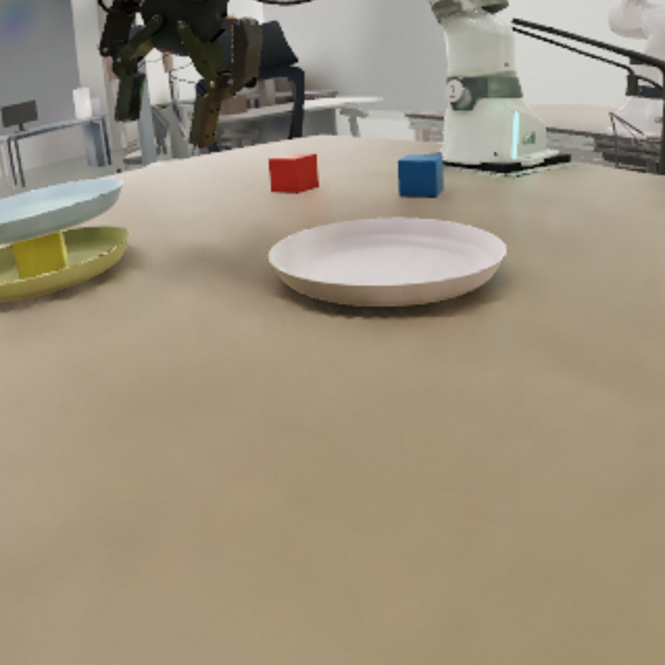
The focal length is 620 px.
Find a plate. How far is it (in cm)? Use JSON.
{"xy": [401, 280], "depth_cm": 46.4}
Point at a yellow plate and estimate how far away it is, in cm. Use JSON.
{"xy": [107, 247], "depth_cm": 61.4}
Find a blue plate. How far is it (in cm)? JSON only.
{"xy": [11, 224], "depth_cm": 45.2}
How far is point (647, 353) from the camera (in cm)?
34.5
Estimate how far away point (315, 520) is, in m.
0.236
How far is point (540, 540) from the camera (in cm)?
21.6
